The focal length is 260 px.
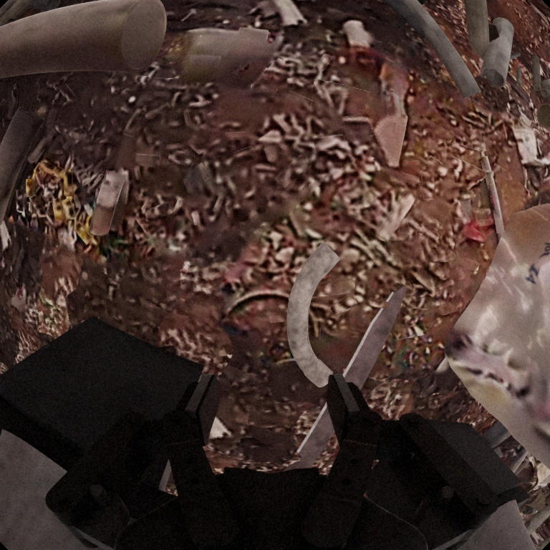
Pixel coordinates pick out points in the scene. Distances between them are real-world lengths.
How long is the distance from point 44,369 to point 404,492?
0.406m

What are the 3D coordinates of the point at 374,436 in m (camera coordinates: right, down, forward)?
(0.037, 0.060, 0.081)

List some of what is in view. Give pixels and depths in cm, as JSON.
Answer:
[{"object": "thin strip", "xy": [485, 164], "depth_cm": 22.1}]

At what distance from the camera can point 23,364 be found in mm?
130

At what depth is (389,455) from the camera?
8.5cm

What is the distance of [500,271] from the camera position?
230mm

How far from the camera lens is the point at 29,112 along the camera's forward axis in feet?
0.595

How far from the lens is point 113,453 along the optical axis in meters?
0.065

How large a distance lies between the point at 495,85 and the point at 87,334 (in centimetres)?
58.1

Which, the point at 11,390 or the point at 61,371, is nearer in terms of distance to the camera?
the point at 11,390

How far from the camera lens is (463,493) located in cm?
4.5

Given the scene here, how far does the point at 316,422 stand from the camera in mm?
268

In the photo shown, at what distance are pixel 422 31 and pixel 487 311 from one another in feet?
1.107

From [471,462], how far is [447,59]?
1.580 ft

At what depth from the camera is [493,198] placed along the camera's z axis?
230mm

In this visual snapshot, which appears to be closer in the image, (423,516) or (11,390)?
(423,516)

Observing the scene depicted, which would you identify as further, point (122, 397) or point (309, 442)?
point (309, 442)

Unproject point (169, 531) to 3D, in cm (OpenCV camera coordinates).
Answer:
(-2.8, 6.7, 4.1)
